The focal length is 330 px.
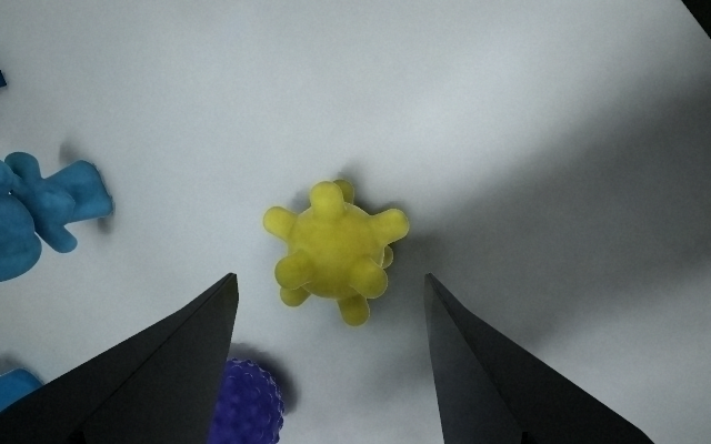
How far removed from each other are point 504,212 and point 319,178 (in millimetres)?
102

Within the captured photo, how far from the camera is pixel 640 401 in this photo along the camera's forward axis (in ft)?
0.593

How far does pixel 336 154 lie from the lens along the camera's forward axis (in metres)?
0.183

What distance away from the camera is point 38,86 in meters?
0.236

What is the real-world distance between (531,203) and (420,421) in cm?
18.0

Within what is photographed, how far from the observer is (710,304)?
5.97 inches

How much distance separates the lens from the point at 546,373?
0.238 feet

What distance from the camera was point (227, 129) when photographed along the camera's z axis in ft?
0.653

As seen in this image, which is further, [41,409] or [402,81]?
[402,81]

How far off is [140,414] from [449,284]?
0.513ft

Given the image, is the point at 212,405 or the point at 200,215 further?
the point at 200,215

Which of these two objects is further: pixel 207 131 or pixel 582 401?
pixel 207 131

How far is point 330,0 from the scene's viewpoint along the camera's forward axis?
15.4cm

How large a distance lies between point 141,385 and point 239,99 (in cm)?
15.8

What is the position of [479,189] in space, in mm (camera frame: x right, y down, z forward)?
(62, -16, 165)

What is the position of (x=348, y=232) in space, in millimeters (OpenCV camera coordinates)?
(-3, 5, 147)

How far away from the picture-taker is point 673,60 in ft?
0.407

